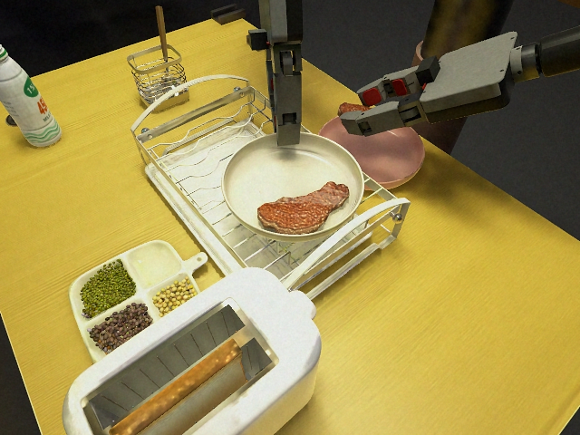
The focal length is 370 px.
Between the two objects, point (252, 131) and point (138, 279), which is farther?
point (252, 131)

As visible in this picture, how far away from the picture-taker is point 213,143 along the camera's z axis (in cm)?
76.1

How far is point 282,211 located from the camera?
21.41 inches

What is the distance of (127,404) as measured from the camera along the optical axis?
38.4 cm

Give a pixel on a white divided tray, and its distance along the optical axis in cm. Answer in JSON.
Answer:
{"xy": [157, 268], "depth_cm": 59.2}

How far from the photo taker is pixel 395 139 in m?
0.786

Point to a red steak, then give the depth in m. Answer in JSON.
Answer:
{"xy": [299, 215], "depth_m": 0.540}

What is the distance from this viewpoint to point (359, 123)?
64.3cm

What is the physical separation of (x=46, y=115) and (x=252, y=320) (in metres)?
0.650

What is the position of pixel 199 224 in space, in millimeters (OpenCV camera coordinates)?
(-154, 12, 639)

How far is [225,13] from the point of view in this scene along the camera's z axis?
1129 mm

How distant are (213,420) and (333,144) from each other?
0.432 metres

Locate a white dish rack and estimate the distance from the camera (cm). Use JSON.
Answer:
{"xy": [294, 276], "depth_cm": 46.2}

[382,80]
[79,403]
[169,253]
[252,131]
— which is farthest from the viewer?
[252,131]

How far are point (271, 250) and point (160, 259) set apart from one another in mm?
178

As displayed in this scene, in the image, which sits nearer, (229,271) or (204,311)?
(204,311)

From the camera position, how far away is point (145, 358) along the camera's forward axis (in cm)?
35.0

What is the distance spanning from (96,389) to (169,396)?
79 mm

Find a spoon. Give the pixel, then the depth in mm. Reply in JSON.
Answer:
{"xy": [164, 46], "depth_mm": 816}

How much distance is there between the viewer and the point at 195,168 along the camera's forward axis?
0.722m

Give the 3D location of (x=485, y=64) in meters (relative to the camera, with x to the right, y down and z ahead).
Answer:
(0.274, -0.214, 0.526)
